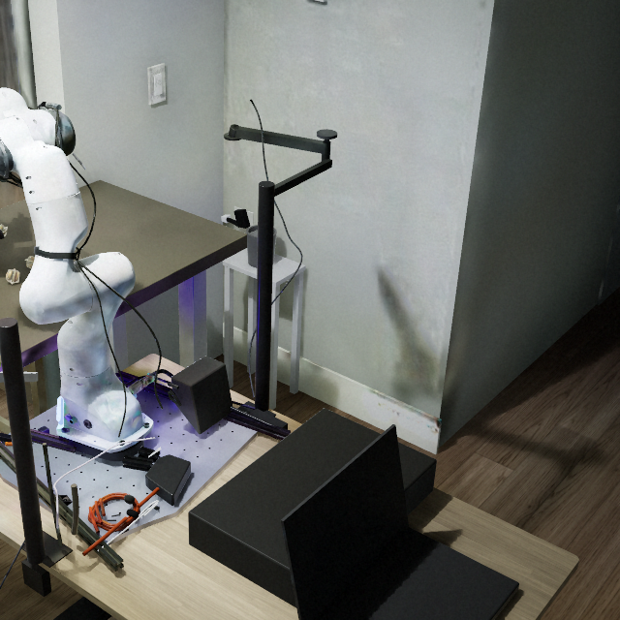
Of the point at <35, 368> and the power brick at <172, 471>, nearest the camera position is the power brick at <172, 471>.
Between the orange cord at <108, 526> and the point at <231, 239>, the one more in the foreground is the orange cord at <108, 526>.
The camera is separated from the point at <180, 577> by 1.99 m.
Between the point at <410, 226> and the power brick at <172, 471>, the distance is 1.37 m.
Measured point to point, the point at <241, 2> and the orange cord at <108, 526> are 1.92 m apart.
